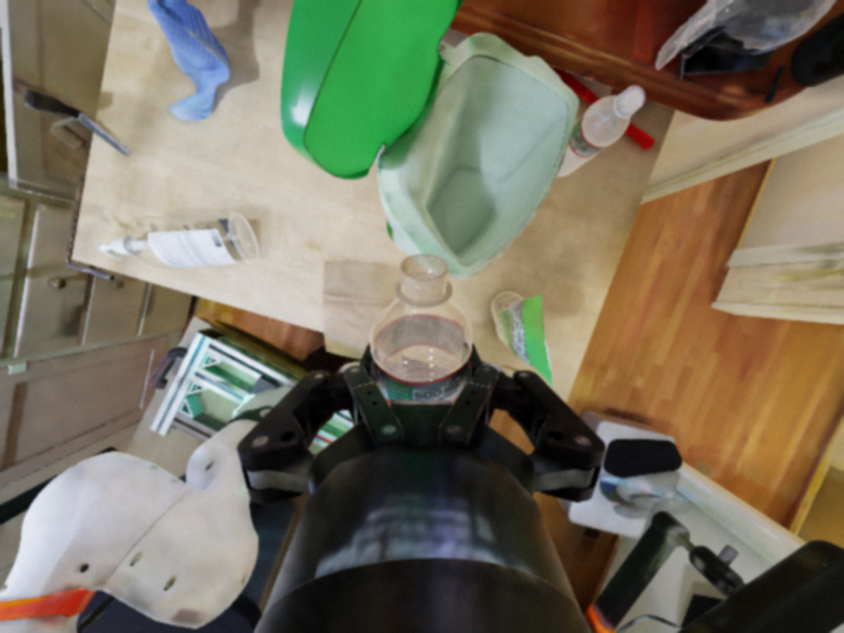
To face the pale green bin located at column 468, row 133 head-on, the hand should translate 3.1 inches right and 8.5 inches up.
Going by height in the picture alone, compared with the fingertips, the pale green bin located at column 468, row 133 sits higher.
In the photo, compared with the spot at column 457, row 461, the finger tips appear higher.
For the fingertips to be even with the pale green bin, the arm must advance 14.4 inches.
